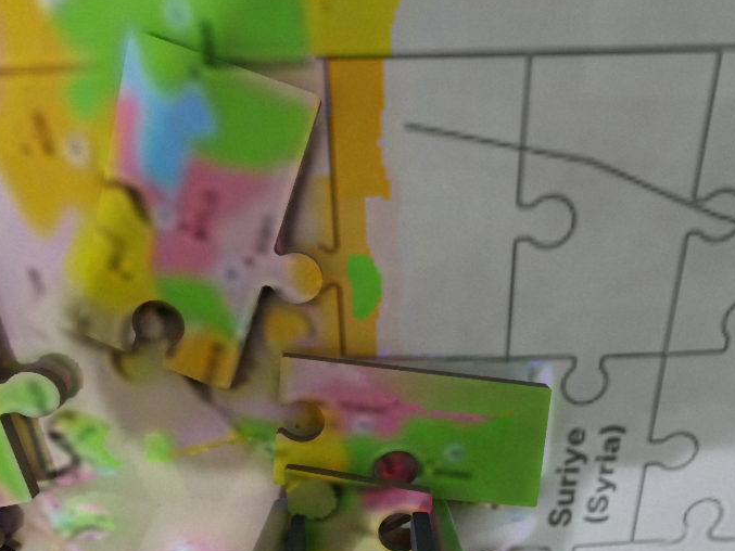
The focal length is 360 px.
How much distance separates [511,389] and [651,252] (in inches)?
1.37

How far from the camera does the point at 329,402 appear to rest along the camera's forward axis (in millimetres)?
65

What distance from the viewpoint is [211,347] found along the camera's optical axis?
0.062 m

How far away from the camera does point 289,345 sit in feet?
0.214

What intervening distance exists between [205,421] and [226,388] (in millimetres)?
10

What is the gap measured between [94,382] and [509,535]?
3.49 inches

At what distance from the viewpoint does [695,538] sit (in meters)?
0.077

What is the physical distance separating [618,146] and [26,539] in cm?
13.4

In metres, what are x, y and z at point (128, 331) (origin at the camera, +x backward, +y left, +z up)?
(-0.061, 0.040, -0.009)

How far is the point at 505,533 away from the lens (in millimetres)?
75

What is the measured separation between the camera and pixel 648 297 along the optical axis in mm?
65

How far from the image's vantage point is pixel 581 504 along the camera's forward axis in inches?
2.93

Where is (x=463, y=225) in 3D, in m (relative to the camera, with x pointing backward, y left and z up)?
(-0.061, -0.016, 0.008)

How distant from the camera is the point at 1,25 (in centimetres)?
5.4

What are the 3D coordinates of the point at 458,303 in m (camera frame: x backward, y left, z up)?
(-0.064, -0.016, -0.005)

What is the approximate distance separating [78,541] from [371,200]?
3.56 inches

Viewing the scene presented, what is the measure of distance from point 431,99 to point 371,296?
0.109 feet

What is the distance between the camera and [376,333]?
6.5 centimetres
